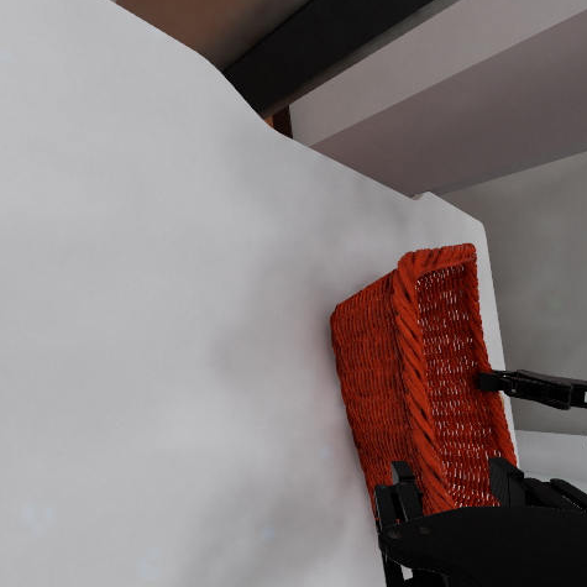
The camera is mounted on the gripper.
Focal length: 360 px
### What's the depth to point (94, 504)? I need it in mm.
158 millimetres.

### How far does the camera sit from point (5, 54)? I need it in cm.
15.8 centimetres.

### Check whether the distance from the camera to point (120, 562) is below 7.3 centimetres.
No.

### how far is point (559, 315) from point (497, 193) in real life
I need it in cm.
33.5 centimetres.

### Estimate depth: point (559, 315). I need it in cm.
83.1 centimetres.

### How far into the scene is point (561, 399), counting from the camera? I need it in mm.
355 millimetres.

